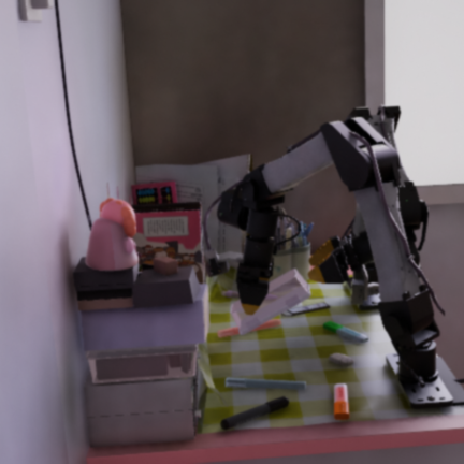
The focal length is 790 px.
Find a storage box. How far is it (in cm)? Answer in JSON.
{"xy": [174, 365], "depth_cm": 117.1}
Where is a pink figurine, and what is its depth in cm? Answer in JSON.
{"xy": [107, 240], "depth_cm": 110.3}
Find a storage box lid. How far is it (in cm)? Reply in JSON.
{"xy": [141, 349], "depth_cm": 115.9}
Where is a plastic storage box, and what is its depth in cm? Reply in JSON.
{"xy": [298, 289], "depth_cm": 151.7}
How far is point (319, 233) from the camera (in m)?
2.130
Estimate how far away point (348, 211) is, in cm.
212.1
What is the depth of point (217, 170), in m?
1.901
